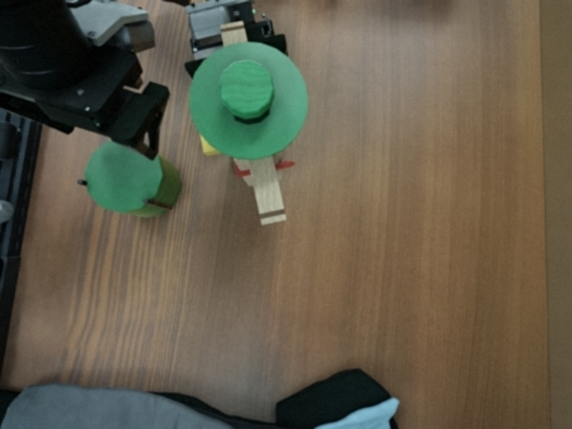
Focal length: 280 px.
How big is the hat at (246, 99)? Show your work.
Physical size: about 9.4 cm
Endpoints: (191, 81), (305, 119)
Size in pixels = sqrt((305 - 191)^2 + (119 - 81)^2) = 120 px
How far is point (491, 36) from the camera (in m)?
0.437
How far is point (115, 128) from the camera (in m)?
0.218
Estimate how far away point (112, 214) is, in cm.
39.2
